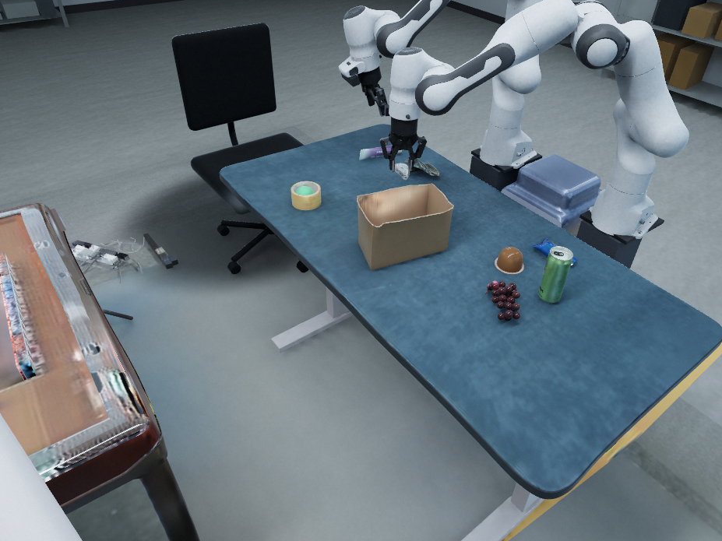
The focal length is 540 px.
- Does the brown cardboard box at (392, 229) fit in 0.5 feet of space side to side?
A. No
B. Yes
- A
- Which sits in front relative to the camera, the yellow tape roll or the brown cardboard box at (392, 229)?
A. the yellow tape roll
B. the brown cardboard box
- B
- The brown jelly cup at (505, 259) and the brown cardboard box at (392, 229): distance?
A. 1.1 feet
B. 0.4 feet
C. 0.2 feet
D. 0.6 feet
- A
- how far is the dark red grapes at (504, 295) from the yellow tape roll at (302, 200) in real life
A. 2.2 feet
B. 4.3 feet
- A
